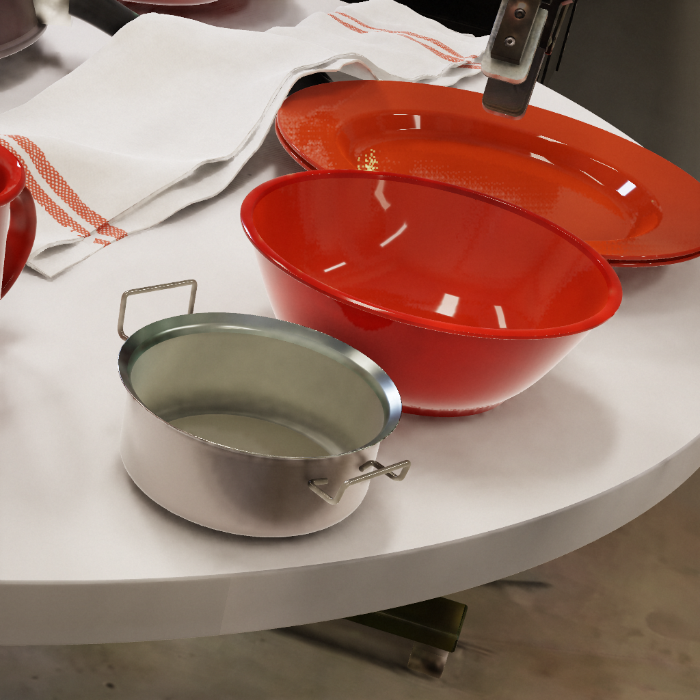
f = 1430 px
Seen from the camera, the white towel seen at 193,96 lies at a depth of 85.0 cm.
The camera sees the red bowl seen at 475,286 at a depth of 66.4 cm.
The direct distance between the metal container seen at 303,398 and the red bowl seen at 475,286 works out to 14.5 cm.
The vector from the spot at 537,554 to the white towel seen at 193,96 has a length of 41.5 cm.
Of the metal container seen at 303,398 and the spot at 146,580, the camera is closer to the spot at 146,580.
